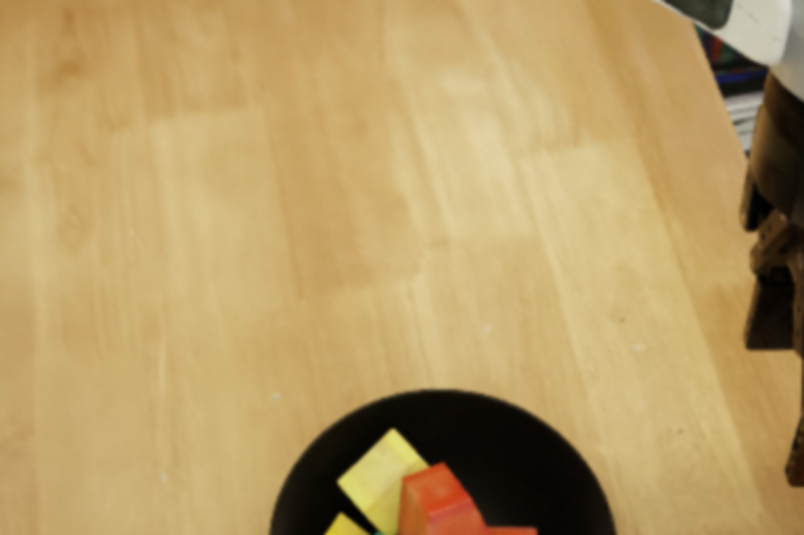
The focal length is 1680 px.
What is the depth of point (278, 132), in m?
1.083
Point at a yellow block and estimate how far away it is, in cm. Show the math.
Pixel: (373, 475)
Edges: (362, 512), (419, 455)
Apparent span = √((419 − 362)² + (512 − 455)²) = 81 px
Actual span ≈ 4.0 cm
Distance from the camera = focal length × actual span / apparent span = 1680 × 4.0 / 81 = 83.0 cm
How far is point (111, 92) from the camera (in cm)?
110.2
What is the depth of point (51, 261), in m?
1.013
